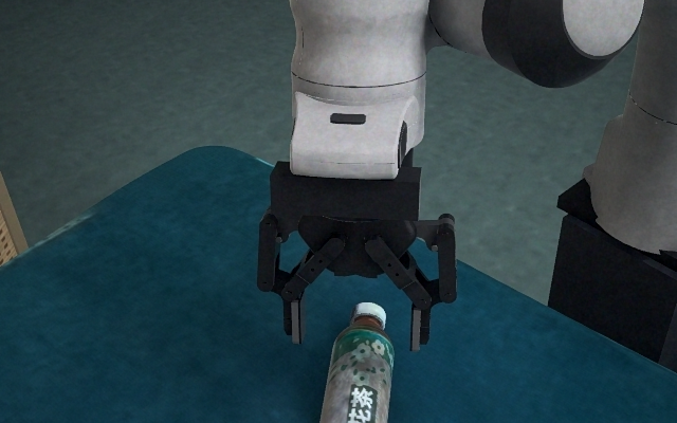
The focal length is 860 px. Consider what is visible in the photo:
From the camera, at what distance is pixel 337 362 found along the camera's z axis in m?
0.700

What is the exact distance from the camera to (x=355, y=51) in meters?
0.515

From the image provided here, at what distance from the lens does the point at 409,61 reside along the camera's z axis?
20.88 inches

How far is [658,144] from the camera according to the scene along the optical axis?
795mm

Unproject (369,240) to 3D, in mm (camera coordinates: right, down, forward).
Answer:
(21, 20, 588)

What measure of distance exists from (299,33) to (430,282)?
0.675 feet

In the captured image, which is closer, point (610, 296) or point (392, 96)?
point (392, 96)

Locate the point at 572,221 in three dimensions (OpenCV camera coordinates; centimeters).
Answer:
(24.7, 1.1, 90.4)

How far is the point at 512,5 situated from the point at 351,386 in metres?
0.332

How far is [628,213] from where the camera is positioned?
848 mm

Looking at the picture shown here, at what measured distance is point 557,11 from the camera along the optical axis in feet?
1.526

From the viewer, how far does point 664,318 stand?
34.08 inches

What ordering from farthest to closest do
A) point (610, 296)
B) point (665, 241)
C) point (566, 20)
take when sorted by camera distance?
point (610, 296) > point (665, 241) > point (566, 20)

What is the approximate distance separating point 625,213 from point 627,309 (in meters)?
0.113

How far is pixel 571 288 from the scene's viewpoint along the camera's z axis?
37.35 inches

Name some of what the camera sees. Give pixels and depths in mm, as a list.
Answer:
- drink bottle (360, 382): 675 mm

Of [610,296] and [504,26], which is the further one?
[610,296]

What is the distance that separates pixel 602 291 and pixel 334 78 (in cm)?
51.3
